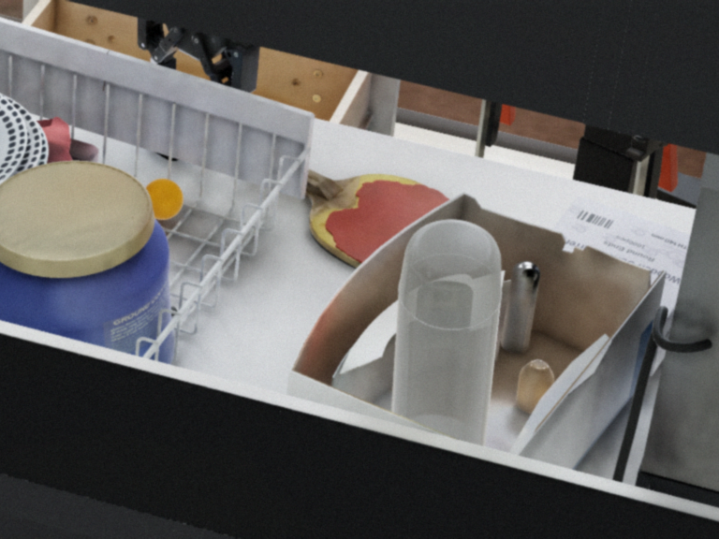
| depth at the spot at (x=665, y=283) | 233 centimetres. |
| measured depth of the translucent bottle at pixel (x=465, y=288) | 200 centimetres. |
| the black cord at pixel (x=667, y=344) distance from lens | 202 centimetres. |
